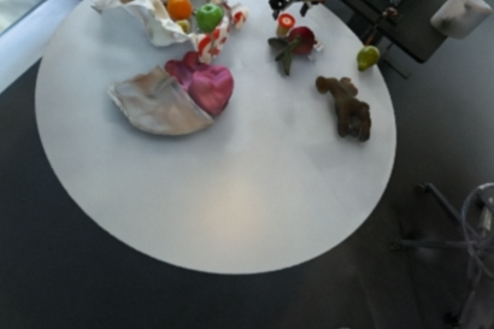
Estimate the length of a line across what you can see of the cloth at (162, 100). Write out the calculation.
Physical size ≈ 15.7 cm
Endpoints: (135, 126), (180, 84)
Size in the image = √((180 − 135)² + (126 − 84)²) = 62 px
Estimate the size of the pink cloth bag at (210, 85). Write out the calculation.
Physical size ≈ 17.1 cm
Endpoints: (183, 57), (228, 103)
Size in the image = √((228 − 183)² + (103 − 57)²) = 64 px
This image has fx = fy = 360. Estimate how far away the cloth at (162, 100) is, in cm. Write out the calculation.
Depth = focal length × physical size ÷ size in the image = 360 × 15.7 ÷ 62 = 91.2 cm
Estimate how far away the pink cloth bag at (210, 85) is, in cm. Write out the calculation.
Depth = focal length × physical size ÷ size in the image = 360 × 17.1 ÷ 64 = 96.2 cm
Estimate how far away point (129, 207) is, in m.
0.830
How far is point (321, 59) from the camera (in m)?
1.123
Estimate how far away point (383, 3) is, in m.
1.200
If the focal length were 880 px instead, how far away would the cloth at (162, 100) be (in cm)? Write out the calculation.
Depth = focal length × physical size ÷ size in the image = 880 × 15.7 ÷ 62 = 222.8 cm
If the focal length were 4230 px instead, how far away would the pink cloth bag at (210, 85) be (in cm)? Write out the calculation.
Depth = focal length × physical size ÷ size in the image = 4230 × 17.1 ÷ 64 = 1130.2 cm
